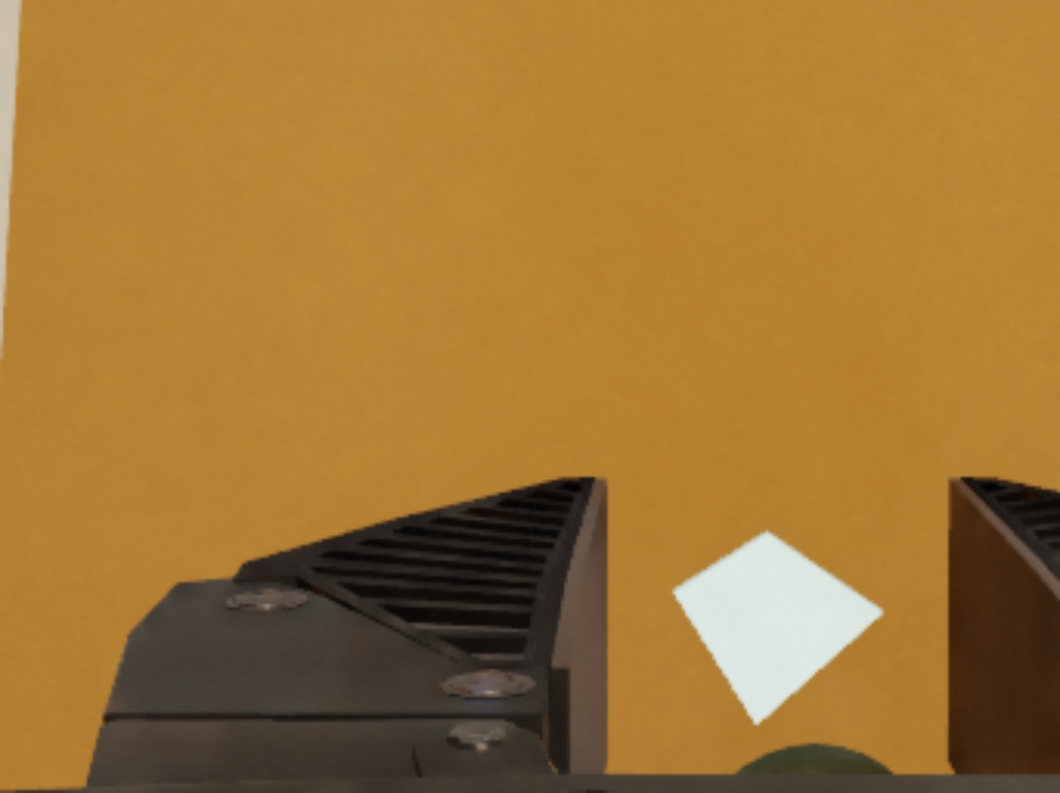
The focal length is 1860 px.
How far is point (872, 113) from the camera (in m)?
0.19
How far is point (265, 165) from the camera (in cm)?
18.9
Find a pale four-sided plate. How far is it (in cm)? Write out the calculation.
Position in the image: (773, 624)
Edge pixels: (722, 558), (820, 669)
Apparent size = sqrt((820 - 722)**2 + (669 - 558)**2) = 148 px
Real size ~ 1.5 cm
Depth = focal length * real size / apparent size = 1860 * 1.5 / 148 = 18.9 cm
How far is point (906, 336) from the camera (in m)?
0.19
